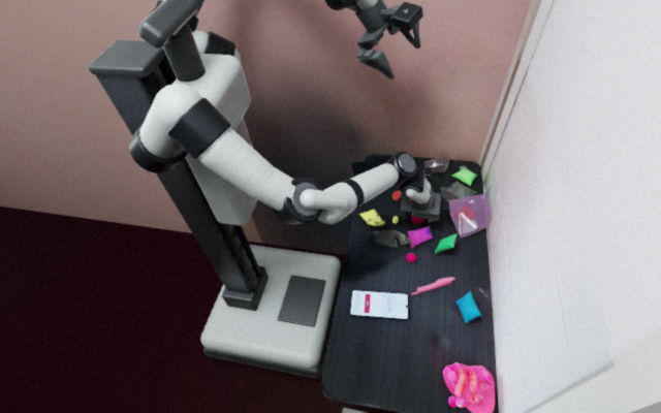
what's the real distance the blue rectangular packet at <466, 302> to the dark grey packet at <457, 189>
Use centimetres. Format: JSON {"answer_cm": 38.4}
Could you tell me the width of the phone? Use centimetres. Format: JSON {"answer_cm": 6.8}
Need depth of the grey-brown packet at <378, 237> from the camera. Use centimetres. Format: JSON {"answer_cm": 106.0}
What's the spatial distance between the translucent purple plastic bag at <478, 211> and the phone at <390, 303>? Use centimetres. Format: JSON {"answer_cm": 36.5}
Which is the more distant of the phone and the dark grey packet at <457, 189>? Format: JSON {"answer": "dark grey packet"}
how wide the translucent purple plastic bag at <478, 211> is? Use centimetres. Format: JSON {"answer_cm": 10.3}
Give the true size of the phone along its longest axis. Use centimetres. Format: JSON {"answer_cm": 14.4}
